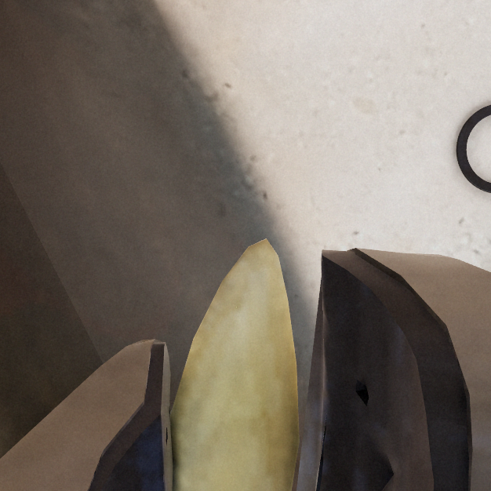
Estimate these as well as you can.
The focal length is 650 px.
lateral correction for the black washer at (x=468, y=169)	right
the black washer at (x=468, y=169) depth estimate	35.9 cm
